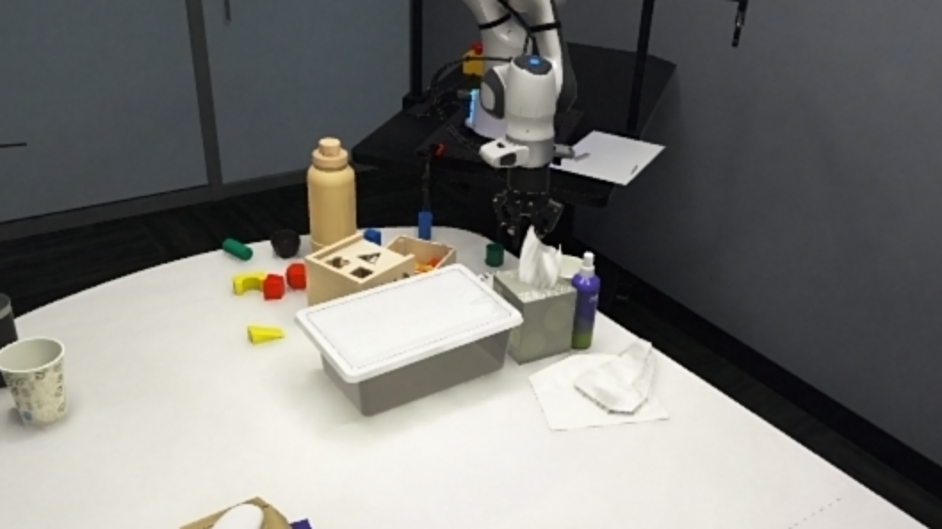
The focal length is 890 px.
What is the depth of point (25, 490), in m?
1.24
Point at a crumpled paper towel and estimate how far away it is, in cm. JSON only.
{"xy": [622, 390], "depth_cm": 152.8}
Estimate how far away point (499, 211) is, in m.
1.69
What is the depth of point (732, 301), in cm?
294.9
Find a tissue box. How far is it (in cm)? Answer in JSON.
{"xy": [549, 337], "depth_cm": 160.7}
